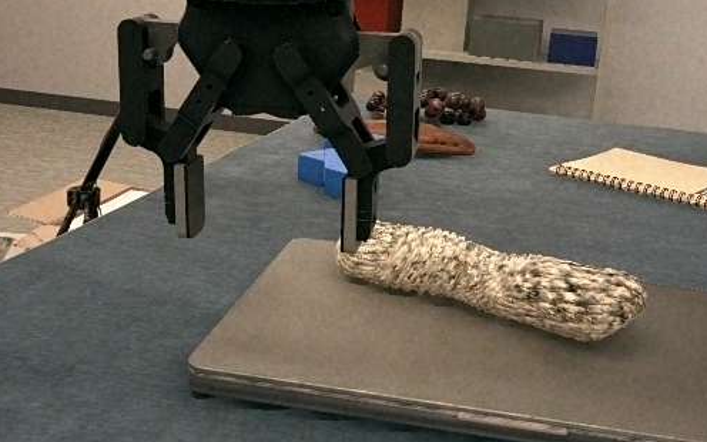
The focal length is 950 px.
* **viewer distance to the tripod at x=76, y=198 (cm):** 149.4
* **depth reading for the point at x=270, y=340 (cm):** 48.1
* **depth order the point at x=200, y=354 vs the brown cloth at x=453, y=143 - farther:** brown cloth at x=453, y=143
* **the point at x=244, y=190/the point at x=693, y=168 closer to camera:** point at x=244, y=190
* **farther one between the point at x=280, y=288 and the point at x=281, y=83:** point at x=280, y=288
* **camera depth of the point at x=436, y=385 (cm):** 44.3
